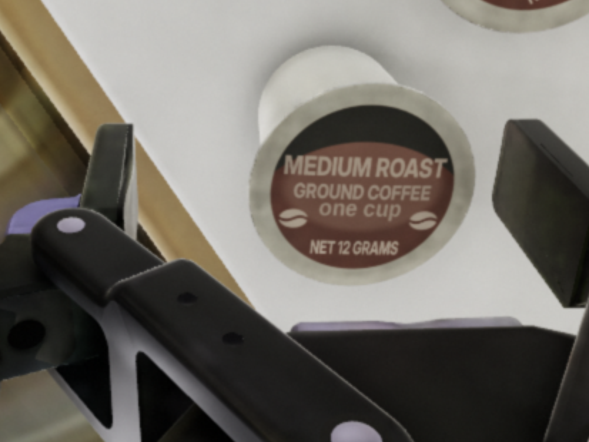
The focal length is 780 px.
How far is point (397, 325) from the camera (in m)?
0.101
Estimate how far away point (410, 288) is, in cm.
23.8
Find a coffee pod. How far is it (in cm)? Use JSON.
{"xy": [385, 154], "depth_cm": 16.6}
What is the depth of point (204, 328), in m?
0.087
